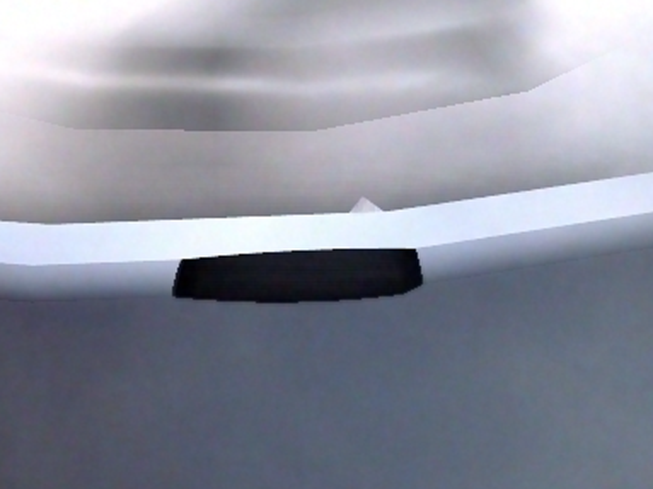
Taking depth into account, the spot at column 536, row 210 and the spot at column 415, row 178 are 1.2 centimeters apart.
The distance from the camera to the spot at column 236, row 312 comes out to 1.8 centimeters.
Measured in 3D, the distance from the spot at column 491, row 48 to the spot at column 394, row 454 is 1.5 centimeters.
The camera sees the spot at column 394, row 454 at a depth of 2.0 centimeters.
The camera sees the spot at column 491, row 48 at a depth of 3.2 centimeters.
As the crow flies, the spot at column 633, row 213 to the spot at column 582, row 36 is 1.5 centimeters.
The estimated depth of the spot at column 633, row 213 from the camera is 1.9 centimeters.
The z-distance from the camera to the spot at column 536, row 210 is 1.9 centimeters.
